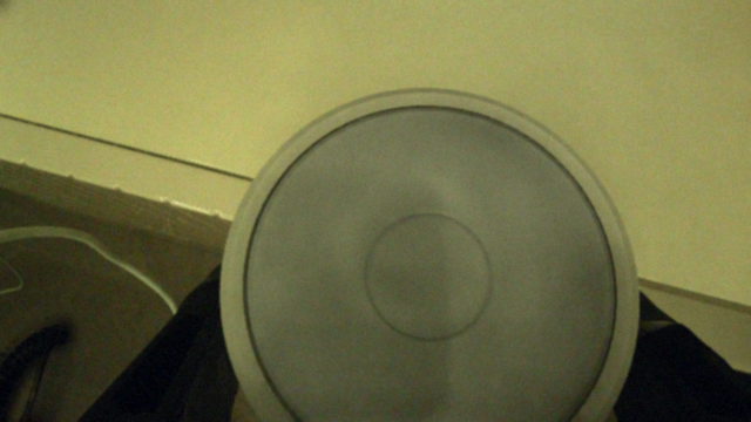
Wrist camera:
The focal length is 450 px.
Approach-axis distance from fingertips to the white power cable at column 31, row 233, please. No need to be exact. 16 cm.
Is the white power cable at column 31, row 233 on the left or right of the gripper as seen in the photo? Left.
